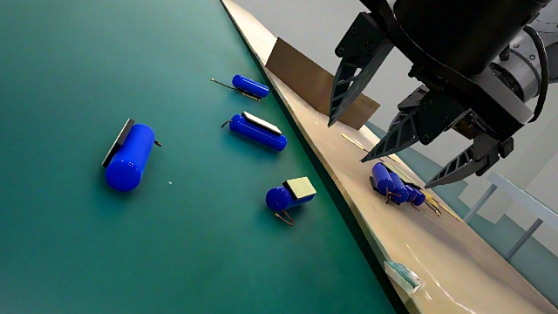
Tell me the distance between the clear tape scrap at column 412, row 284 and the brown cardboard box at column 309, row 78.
0.557 m
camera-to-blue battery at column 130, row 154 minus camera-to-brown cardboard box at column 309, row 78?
-0.561 m
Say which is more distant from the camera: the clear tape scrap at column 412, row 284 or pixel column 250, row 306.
the clear tape scrap at column 412, row 284
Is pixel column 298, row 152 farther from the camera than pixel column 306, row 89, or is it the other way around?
pixel column 306, row 89
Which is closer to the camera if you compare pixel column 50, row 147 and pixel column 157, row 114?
pixel column 50, row 147
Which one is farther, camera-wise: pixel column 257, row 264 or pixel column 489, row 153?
pixel column 489, row 153
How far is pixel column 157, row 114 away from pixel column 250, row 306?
0.206 m
